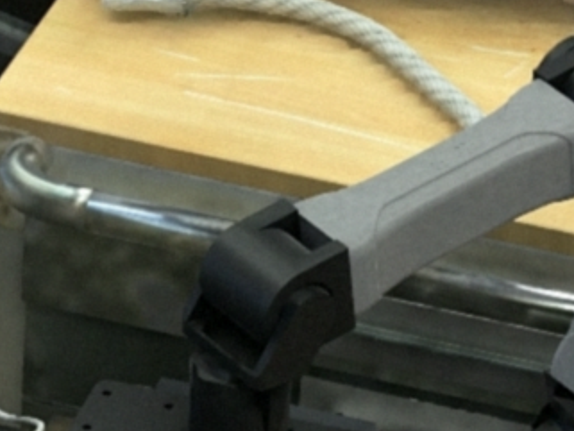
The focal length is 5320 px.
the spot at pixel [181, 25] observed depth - 3.76 metres
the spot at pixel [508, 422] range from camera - 3.65 metres
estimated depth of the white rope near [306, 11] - 3.77 metres
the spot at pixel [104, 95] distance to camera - 3.68 metres
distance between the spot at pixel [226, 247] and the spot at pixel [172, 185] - 0.44 metres
